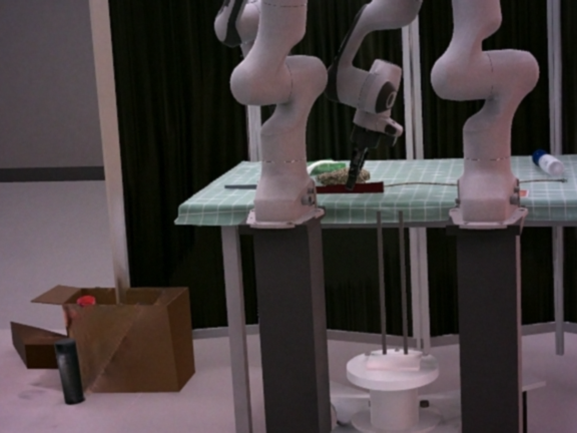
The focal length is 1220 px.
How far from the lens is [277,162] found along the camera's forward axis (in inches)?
116.85

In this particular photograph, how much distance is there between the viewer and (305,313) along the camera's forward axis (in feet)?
9.92

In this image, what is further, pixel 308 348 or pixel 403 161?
pixel 403 161

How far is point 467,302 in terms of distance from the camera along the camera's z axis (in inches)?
114.86

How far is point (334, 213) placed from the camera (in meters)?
3.20

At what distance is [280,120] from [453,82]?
439mm

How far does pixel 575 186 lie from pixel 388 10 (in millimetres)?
716

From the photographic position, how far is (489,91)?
9.245 ft

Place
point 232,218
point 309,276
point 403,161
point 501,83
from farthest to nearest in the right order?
1. point 403,161
2. point 232,218
3. point 309,276
4. point 501,83

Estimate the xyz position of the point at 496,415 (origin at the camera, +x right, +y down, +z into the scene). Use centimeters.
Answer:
(50.6, 48.4, 296.5)

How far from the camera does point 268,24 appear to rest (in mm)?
2877

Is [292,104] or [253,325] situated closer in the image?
[292,104]

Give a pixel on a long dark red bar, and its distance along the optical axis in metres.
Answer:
(372, 186), 3.231 metres

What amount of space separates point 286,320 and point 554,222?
74.5 centimetres

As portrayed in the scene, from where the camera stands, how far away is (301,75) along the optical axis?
2944mm

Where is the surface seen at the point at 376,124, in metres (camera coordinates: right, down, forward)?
(0.227, -0.238, 3.167)

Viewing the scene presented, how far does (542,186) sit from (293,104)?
75.5 cm

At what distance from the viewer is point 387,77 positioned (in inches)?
121.76
